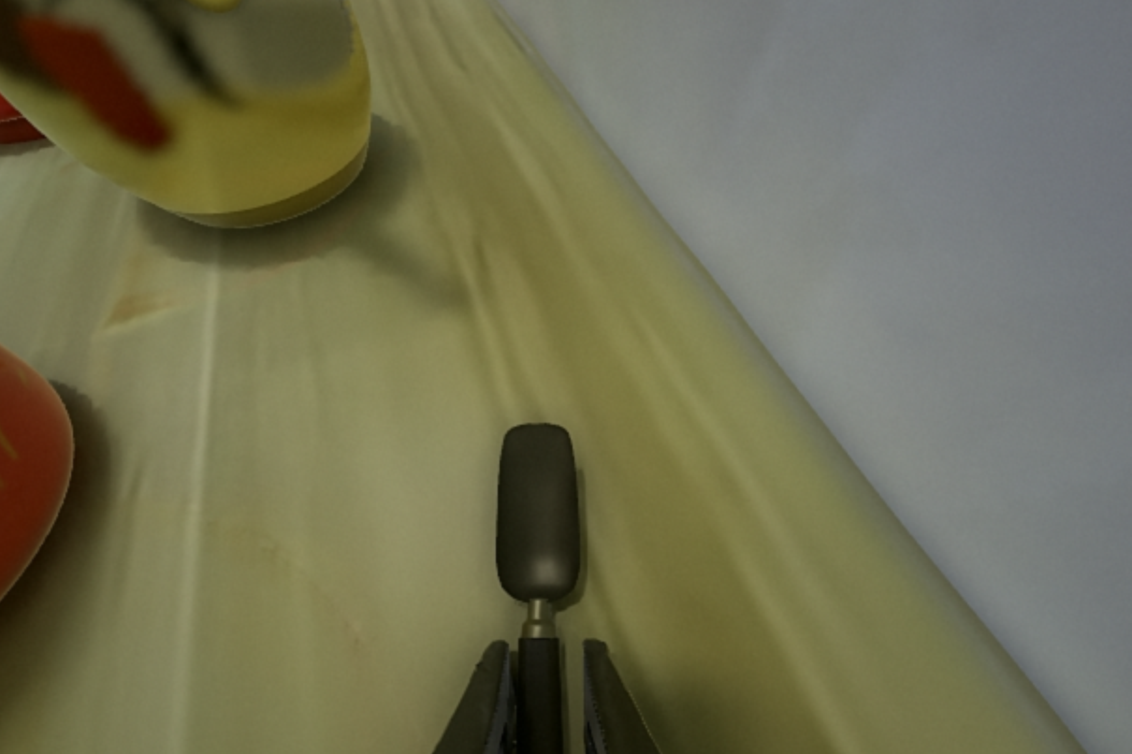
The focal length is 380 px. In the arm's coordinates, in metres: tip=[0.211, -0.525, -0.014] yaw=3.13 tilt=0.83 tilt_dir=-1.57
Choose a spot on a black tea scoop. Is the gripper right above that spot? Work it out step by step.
Black tea scoop: pixel (532, 500)
Going straight down, the gripper lands at: (546, 657)
Offset right in the image ≈ -0.003 m
Offset up in the image ≈ 0.037 m
Image right, in the arm's axes = (cos(yaw), sin(yaw)) = (cos(3.13), sin(3.13)) = (-1.000, 0.012)
Image up, in the arm's axes = (-sin(yaw), cos(yaw)) = (-0.012, -1.000)
Move = offset right * image right + offset up * image up = -0.003 * (-1.000, 0.012) + 0.037 * (-0.012, -1.000) = (0.003, -0.037) m
New position = tip + move = (0.211, -0.525) + (0.003, -0.037) = (0.214, -0.562) m
Length of the move = sqrt(0.003^2 + (-0.037)^2) = 0.037 m
Lined up (within 0.02 m)? 0.037 >= 0.02, so no
